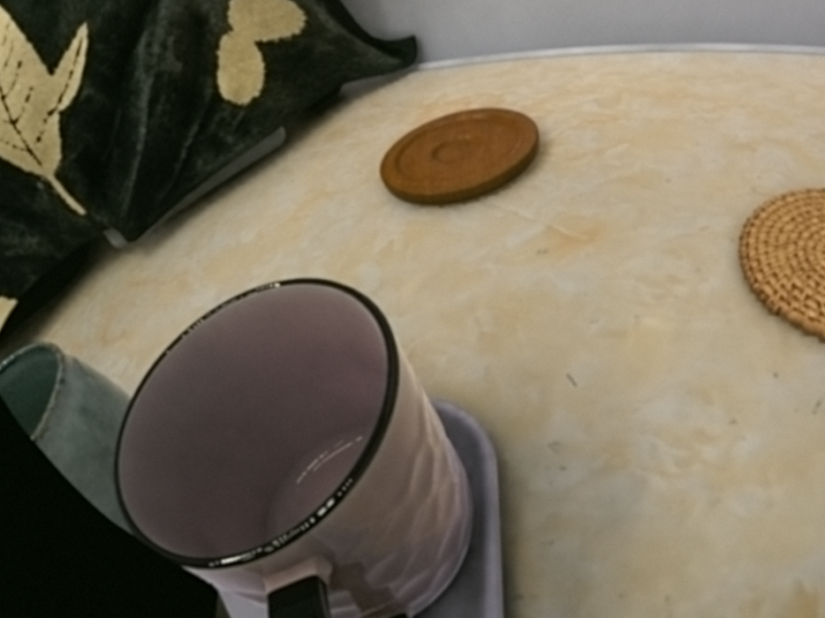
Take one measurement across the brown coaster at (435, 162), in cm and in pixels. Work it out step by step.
Physical size ≈ 10.7 cm
Edges: (383, 182), (538, 131)
Size in the image = √((538 - 383)² + (182 - 131)²) = 163 px
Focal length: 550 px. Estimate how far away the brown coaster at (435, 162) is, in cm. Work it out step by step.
Depth = focal length · physical size / size in the image = 550 · 10.7 / 163 = 36.1 cm
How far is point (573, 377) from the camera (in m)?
0.22
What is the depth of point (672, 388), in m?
0.20
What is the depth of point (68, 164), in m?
0.33
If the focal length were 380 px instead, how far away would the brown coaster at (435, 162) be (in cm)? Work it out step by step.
Depth = focal length · physical size / size in the image = 380 · 10.7 / 163 = 24.9 cm
